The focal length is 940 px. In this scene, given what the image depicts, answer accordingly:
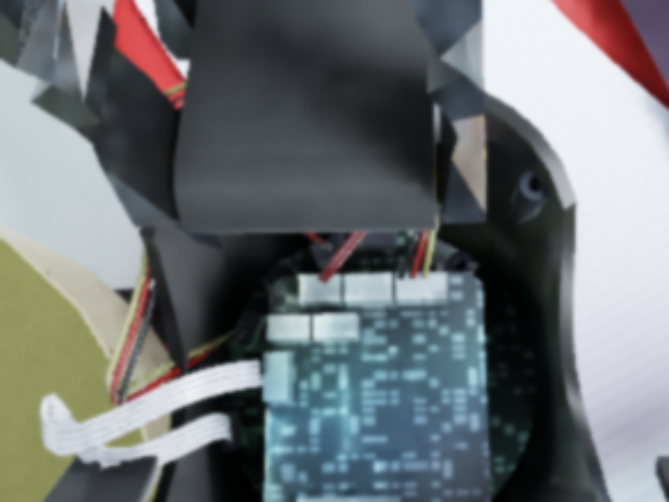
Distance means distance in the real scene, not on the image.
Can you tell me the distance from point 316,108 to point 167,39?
2.0 cm

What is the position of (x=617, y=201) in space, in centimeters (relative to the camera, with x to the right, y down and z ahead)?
(15.9, -2.7, 51.6)

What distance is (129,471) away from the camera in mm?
147

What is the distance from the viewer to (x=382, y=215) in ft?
0.28

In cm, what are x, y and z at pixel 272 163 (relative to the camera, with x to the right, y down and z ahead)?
(-0.5, -0.8, 8.5)

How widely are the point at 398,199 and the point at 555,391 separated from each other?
0.09 m

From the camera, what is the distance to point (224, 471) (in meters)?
0.17

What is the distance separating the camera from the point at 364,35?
3.48 inches

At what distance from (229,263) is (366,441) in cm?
4.4

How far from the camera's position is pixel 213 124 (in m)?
0.09

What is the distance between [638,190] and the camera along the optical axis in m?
0.52

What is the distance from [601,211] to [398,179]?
0.46m

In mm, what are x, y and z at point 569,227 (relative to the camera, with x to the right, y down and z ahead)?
(37, -4, 146)

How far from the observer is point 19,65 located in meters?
0.07

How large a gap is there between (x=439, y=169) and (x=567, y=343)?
0.08 meters

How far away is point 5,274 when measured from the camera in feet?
2.15

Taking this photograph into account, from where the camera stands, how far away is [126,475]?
0.15 metres
